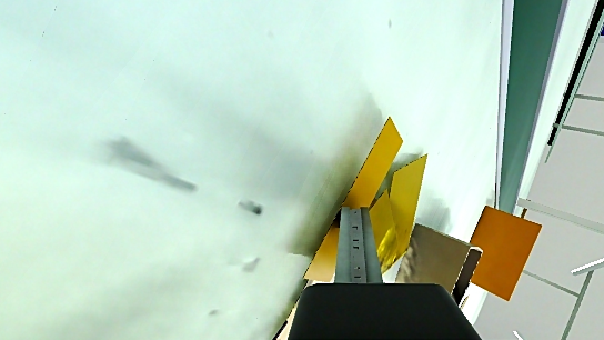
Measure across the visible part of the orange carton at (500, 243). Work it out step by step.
Physical size ≈ 16.5 cm
Edges: (481, 287), (513, 215)
Size in the image = √((513 - 481)² + (287 - 215)²) = 79 px
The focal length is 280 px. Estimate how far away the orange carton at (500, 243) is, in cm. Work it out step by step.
Depth = focal length · physical size / size in the image = 280 · 16.5 / 79 = 58.5 cm
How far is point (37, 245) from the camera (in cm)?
6.3
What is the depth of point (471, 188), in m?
0.434
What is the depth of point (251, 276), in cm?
12.1
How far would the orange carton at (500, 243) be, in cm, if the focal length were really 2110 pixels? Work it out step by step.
Depth = focal length · physical size / size in the image = 2110 · 16.5 / 79 = 440.7 cm
